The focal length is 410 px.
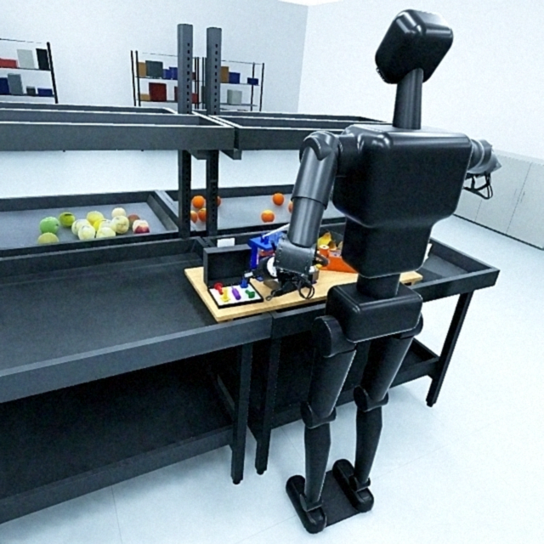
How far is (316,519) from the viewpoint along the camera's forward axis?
157.2 centimetres

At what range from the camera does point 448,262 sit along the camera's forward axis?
2.067 metres

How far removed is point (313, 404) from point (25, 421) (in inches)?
47.01

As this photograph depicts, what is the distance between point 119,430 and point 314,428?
814 mm

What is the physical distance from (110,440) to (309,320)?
0.947 meters

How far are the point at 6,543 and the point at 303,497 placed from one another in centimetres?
108.4

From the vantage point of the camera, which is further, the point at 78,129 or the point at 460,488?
the point at 460,488

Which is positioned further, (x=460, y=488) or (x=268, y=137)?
(x=460, y=488)

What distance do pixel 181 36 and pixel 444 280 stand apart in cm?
141.5

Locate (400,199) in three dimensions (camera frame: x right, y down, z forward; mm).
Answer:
(318, -179, 1011)

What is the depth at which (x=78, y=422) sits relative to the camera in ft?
5.555

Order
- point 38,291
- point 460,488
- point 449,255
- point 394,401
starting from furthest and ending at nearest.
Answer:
point 394,401 > point 449,255 > point 460,488 > point 38,291

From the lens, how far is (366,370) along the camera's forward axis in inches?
58.25

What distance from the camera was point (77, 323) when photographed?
1345mm

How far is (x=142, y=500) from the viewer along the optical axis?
5.421 ft

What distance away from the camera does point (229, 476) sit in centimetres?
178.0

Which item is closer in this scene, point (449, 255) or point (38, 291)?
point (38, 291)

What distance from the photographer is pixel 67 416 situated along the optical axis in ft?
5.630

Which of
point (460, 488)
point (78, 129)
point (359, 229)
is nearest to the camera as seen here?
point (359, 229)

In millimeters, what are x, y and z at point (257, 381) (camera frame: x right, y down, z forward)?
(-73, 535, 2006)

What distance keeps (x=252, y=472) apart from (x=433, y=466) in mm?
847

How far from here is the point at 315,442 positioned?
1.441 m

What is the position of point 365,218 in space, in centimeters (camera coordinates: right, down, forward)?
(23.1, -13.4, 101.8)
